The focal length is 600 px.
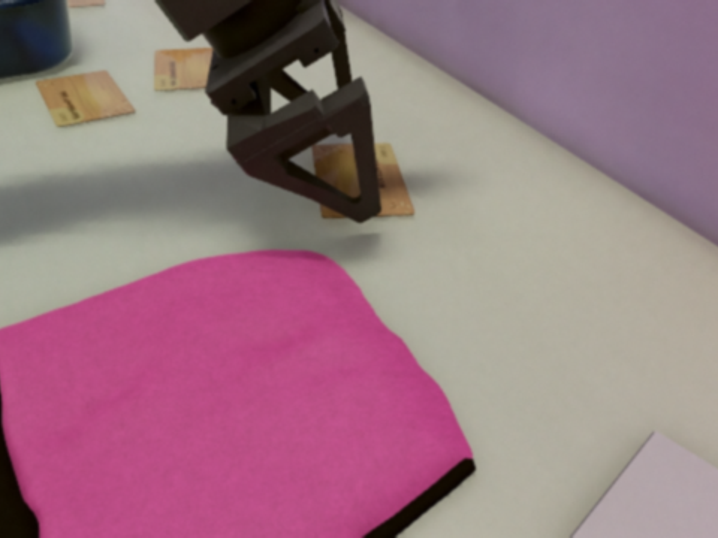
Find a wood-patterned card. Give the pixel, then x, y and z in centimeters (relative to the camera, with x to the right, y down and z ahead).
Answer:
(83, 103), at (-20.3, -12.2, 44.0)

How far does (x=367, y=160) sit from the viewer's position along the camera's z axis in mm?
294

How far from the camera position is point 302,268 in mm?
299

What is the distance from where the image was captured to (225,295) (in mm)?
277

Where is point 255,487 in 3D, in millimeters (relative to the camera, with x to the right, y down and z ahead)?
(-35, 74, 204)

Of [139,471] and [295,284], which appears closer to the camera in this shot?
[139,471]

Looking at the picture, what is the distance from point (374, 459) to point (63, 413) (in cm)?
11.7

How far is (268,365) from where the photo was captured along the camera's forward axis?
245mm

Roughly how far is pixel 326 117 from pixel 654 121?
0.20 meters

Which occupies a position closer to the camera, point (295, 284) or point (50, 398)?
point (50, 398)

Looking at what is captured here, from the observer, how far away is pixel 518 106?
1.496ft

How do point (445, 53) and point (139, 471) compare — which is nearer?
point (139, 471)

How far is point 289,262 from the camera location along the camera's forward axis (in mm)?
301

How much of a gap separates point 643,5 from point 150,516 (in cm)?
32.9

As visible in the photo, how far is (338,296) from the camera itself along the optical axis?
28.5cm

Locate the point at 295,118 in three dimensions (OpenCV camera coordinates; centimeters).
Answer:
(-2.8, -6.6, 26.3)

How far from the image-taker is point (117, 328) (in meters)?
0.26
